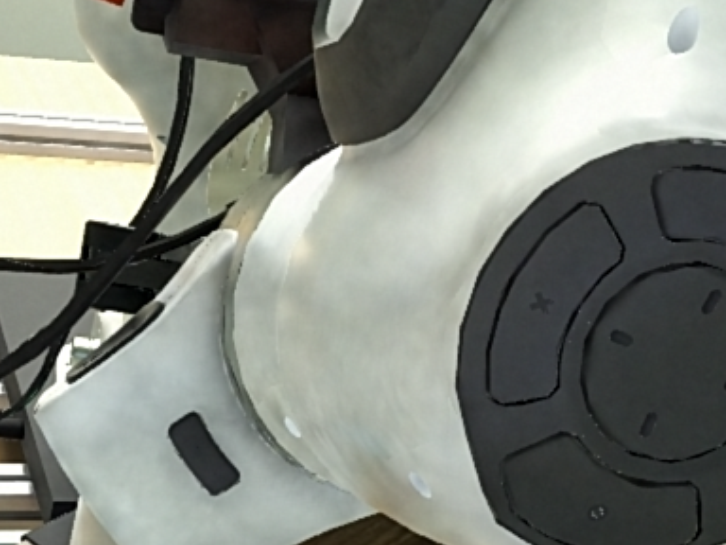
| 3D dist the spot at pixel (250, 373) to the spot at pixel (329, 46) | 82mm |
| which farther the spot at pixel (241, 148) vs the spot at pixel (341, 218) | the spot at pixel (241, 148) |
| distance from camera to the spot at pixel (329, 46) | 309mm |
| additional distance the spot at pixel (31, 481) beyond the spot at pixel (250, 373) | 720mm |
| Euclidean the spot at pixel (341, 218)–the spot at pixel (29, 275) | 1000mm |
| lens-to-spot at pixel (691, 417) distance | 250mm |
